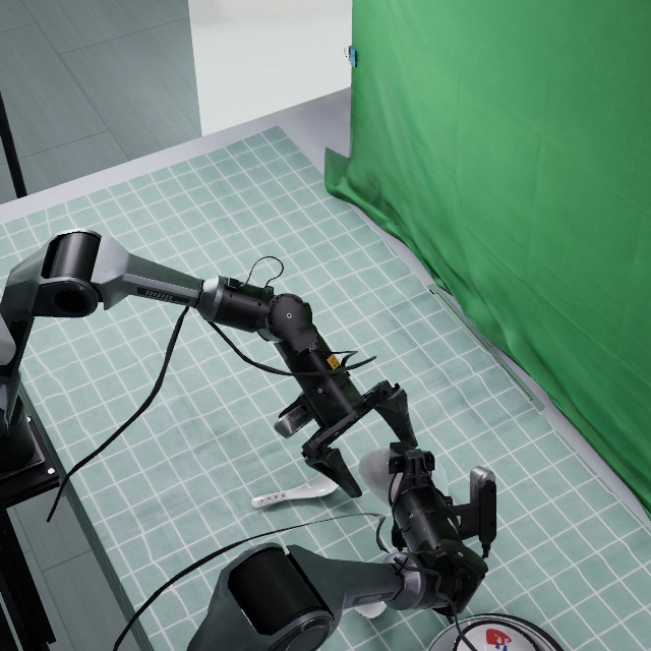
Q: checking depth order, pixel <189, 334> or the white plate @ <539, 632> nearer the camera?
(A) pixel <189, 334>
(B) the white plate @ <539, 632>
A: B
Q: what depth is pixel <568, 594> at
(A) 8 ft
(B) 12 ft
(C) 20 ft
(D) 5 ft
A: D
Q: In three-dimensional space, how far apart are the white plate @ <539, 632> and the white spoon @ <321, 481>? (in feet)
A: 1 ft
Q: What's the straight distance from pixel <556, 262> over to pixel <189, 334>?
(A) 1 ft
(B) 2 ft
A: B
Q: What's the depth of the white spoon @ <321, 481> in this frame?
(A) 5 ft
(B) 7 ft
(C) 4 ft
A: A
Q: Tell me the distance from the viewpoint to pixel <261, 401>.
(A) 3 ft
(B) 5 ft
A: B
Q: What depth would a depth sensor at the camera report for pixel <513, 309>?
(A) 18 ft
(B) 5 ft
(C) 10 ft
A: B
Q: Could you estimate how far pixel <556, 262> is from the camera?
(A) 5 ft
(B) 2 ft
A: A
